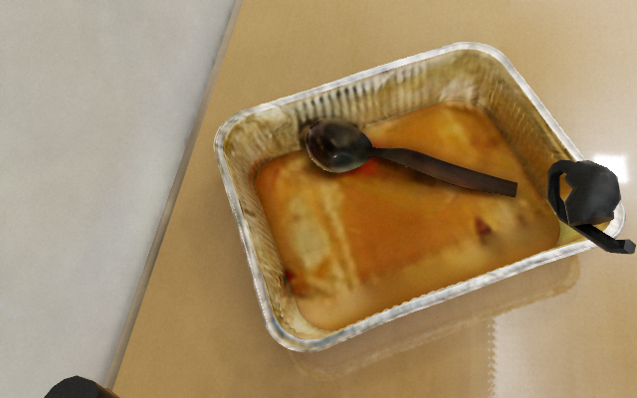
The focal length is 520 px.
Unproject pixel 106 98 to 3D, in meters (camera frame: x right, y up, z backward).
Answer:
(-0.199, 0.095, -0.489)

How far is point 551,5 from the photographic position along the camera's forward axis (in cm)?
66.8

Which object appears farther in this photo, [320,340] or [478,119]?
[478,119]

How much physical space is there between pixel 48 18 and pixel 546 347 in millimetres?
499

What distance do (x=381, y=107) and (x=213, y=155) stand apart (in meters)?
0.20

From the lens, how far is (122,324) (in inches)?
21.69

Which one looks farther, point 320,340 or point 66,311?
point 66,311

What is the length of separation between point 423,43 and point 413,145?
0.539 ft

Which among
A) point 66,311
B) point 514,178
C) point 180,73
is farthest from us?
point 180,73

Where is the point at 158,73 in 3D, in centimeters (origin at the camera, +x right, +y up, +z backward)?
(-17.9, 14.1, -58.1)

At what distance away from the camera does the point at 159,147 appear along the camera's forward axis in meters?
0.60

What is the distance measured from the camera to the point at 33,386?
1.387 ft

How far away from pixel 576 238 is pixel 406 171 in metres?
0.18

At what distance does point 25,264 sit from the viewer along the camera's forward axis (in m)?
0.40

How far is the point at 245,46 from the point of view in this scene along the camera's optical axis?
0.69 metres

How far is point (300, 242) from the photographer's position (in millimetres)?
534

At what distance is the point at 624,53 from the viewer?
616mm
